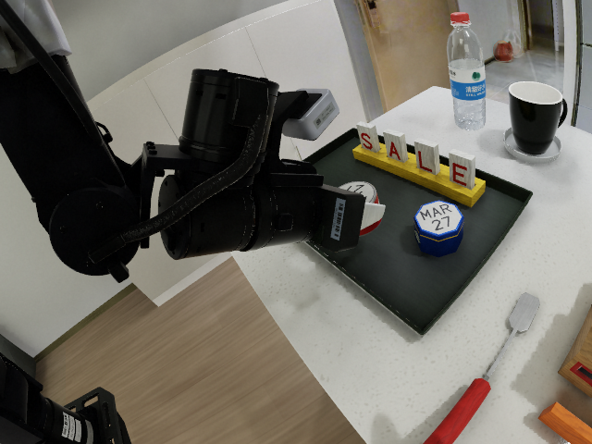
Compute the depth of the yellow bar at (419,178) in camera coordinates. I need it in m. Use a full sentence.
The yellow bar at (419,178) is at a depth of 0.401 m.
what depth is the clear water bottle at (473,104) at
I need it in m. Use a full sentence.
The clear water bottle at (473,104) sits 0.429 m from the camera.
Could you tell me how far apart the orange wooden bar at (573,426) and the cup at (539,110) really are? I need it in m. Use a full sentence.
Taking depth into account, the orange wooden bar at (573,426) and the cup at (539,110) are 0.382 m apart.
